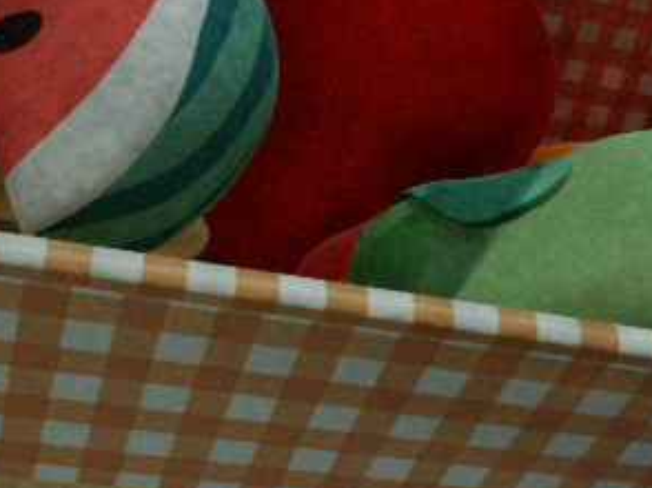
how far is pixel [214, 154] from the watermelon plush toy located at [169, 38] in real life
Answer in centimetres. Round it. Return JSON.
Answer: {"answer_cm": 2}
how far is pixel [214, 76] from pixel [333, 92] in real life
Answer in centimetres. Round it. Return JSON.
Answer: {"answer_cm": 5}
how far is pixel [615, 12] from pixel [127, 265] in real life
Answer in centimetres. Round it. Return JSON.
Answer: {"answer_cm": 21}
